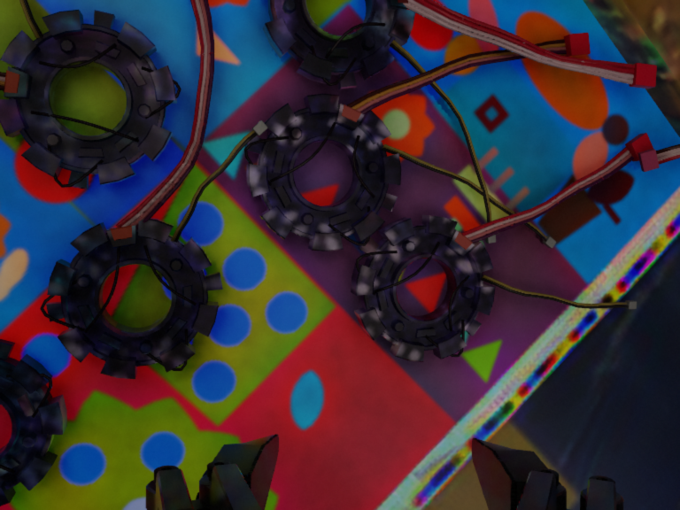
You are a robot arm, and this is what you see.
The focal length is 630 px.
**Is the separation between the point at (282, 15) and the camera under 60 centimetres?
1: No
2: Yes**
2

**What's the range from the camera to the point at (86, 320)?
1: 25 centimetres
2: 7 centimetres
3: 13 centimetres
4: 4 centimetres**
1

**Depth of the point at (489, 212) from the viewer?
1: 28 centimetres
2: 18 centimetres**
1

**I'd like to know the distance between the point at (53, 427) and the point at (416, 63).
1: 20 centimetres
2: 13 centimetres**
1

